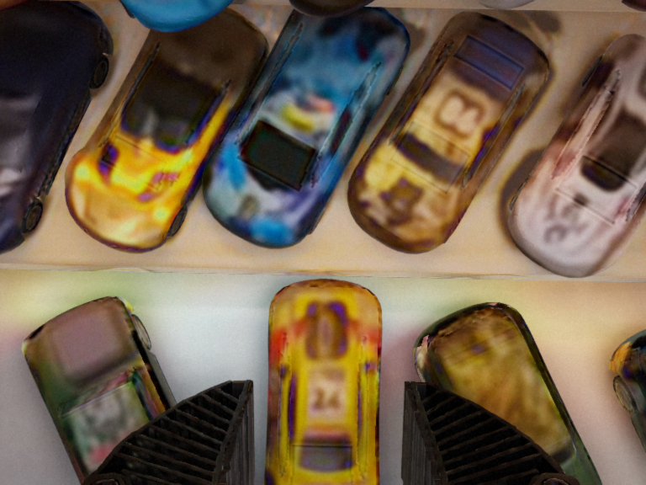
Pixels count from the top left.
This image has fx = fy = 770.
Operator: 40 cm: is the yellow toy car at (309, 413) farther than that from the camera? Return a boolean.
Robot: false
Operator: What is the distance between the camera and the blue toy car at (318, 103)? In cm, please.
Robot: 19.0 cm
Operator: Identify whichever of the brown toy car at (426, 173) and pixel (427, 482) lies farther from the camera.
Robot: the brown toy car at (426, 173)
